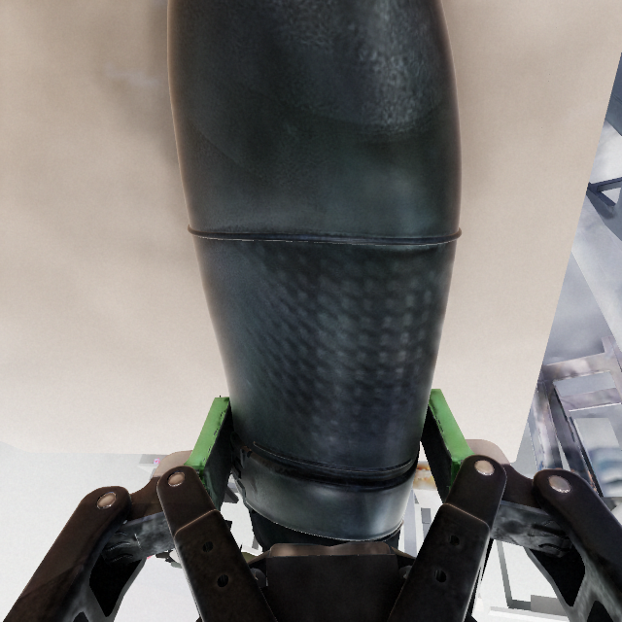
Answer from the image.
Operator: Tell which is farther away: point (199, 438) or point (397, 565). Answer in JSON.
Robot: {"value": "point (199, 438)"}
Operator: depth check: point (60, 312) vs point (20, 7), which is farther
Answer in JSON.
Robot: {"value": "point (60, 312)"}
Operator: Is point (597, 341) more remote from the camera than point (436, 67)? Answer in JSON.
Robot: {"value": true}
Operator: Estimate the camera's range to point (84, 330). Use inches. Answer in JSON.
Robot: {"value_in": 9}
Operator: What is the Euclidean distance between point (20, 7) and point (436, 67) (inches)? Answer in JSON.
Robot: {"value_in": 4}
